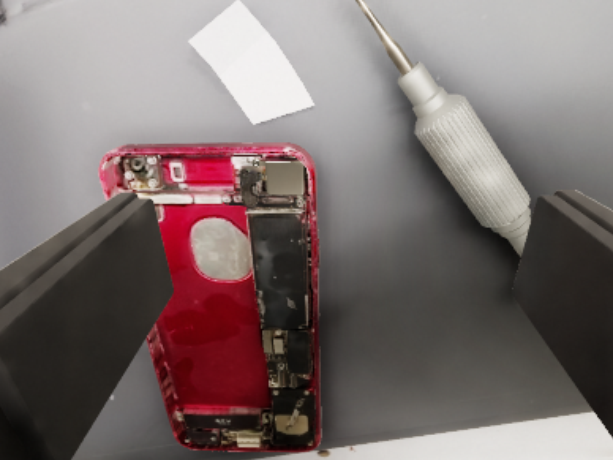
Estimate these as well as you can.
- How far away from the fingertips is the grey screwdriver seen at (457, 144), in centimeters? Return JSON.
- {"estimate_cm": 4.6}
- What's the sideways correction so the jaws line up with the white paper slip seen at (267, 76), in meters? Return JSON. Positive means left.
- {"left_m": 0.020}
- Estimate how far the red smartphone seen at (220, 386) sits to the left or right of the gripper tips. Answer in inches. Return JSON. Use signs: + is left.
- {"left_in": 1.8}
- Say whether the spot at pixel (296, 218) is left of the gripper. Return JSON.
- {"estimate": true}
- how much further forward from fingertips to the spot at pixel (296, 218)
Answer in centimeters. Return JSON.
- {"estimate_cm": 4.2}
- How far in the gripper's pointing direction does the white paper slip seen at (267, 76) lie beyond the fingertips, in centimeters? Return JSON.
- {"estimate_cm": 4.6}
